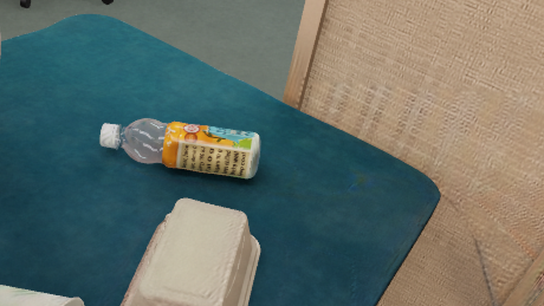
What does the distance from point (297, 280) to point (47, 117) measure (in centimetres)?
40.9

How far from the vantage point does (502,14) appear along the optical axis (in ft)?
2.350

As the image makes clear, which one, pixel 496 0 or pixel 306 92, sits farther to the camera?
pixel 306 92

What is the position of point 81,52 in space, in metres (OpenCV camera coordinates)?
(-0.309, -0.163, 0.919)

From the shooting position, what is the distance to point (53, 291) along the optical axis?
0.553m

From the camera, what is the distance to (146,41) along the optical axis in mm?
989

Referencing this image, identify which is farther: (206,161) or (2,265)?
(206,161)

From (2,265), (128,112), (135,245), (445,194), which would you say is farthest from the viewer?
(445,194)

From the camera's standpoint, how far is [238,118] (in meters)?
0.853

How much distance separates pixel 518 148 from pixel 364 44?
0.264 meters

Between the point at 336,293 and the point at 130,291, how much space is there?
219 mm

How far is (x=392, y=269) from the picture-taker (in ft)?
2.168

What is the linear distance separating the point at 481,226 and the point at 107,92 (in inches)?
23.75

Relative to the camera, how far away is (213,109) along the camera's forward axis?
861 mm

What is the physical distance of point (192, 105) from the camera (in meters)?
0.857

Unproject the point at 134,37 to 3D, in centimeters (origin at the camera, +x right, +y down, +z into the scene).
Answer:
(-24.2, -20.3, 99.4)

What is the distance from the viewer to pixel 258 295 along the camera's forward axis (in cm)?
59.4

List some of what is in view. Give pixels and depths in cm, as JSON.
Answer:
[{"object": "orange juice bottle", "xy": [179, 140], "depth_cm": 69.5}]
